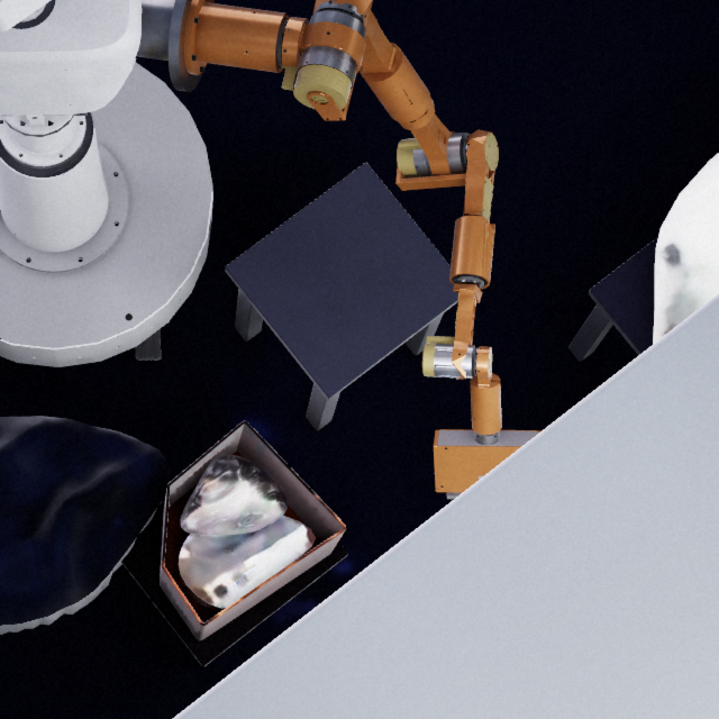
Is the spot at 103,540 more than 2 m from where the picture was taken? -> yes
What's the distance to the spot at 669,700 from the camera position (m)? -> 2.92 m
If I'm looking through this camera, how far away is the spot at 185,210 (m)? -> 4.62 m
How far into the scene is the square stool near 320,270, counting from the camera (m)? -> 4.50 m
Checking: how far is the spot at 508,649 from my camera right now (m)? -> 2.92 m
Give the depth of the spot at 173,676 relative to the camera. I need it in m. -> 4.78 m
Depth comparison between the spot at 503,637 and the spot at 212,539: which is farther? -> the spot at 212,539
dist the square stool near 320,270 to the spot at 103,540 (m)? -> 0.57 m
